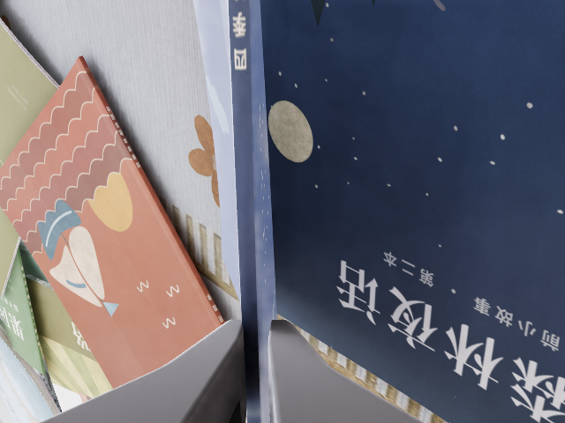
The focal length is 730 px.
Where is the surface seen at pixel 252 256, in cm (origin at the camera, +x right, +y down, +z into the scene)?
(-0.4, 0.7, 10.6)

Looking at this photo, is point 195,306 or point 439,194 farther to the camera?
point 195,306

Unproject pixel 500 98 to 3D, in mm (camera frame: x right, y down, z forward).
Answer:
(56, -29, 185)

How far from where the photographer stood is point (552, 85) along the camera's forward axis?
17.3 centimetres

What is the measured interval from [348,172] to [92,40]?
171 millimetres

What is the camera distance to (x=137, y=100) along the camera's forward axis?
13.31 inches

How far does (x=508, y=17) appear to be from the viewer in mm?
174

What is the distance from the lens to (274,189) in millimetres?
275

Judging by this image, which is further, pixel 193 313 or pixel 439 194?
pixel 193 313

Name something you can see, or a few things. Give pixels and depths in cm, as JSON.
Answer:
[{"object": "red book", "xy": [154, 285], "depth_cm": 38.5}]

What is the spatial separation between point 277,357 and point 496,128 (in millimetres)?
119

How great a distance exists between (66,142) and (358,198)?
20.9 cm

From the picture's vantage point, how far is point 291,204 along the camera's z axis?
0.271m

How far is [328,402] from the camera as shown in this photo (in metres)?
0.073

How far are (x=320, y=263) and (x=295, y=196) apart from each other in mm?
27

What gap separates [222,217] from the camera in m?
0.298

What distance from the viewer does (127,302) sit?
414 mm

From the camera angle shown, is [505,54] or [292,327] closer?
[292,327]
